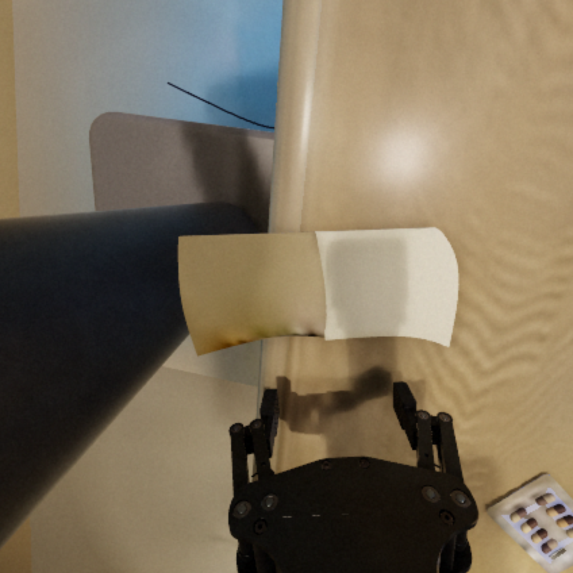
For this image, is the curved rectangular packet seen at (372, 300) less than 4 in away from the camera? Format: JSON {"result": false}
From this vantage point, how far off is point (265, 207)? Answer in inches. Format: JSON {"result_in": 23.3}
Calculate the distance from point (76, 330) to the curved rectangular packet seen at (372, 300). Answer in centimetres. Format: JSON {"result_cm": 16.6}
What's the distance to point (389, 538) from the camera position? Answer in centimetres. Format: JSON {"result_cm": 9.2}
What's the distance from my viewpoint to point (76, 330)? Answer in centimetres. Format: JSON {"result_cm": 16.2}
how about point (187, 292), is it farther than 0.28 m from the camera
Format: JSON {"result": false}
